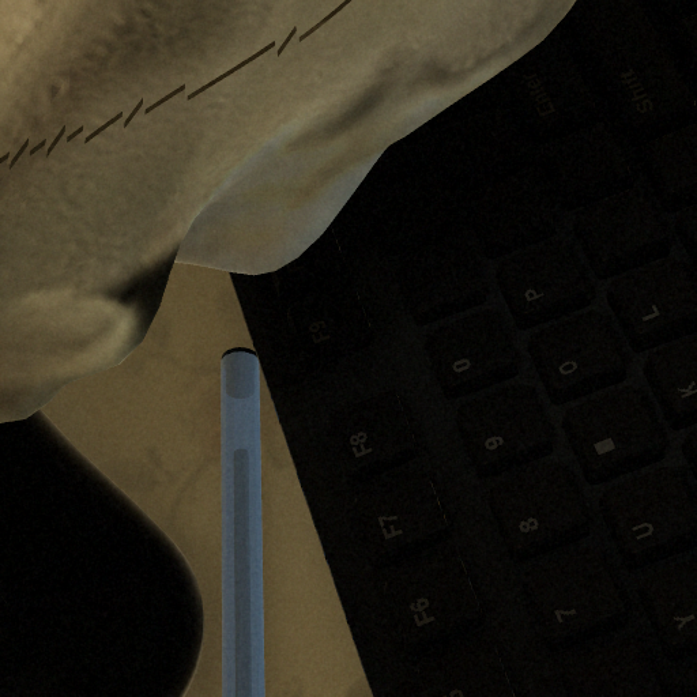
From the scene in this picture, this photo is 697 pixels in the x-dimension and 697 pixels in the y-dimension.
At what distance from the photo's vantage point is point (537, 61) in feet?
1.389

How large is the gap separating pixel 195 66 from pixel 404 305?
9.6cm

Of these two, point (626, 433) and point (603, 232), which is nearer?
point (626, 433)

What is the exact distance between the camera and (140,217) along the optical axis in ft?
1.081

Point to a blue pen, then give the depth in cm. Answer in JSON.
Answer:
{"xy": [236, 437], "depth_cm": 41.4}

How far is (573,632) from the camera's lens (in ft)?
1.135

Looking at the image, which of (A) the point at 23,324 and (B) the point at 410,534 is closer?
(A) the point at 23,324

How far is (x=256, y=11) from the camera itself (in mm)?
312

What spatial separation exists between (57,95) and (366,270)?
0.337 feet

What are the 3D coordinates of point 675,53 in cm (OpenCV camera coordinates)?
(6.7, -6.0, 42.2)

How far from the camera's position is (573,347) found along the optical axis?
0.379 metres

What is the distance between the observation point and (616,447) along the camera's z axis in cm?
36.5

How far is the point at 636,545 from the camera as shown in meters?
0.352

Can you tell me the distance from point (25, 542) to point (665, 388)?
12.5 cm

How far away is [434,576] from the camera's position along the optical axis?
1.174 feet

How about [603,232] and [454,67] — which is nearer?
[454,67]

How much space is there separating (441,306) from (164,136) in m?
0.089

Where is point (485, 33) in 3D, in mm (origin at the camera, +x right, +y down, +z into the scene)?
(22, -50, 327)
